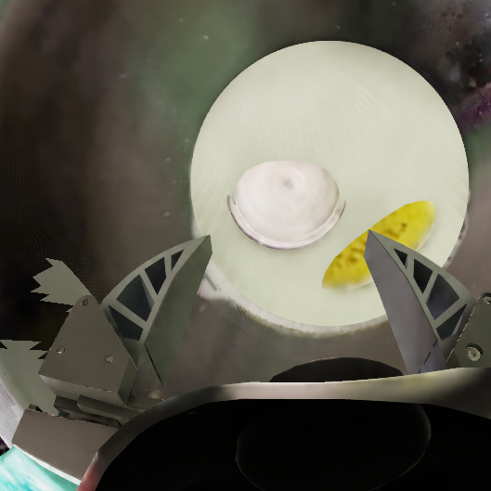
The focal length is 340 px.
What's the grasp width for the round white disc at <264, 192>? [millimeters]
Close to 88 mm.
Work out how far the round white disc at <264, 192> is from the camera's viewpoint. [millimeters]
Around 277 mm.
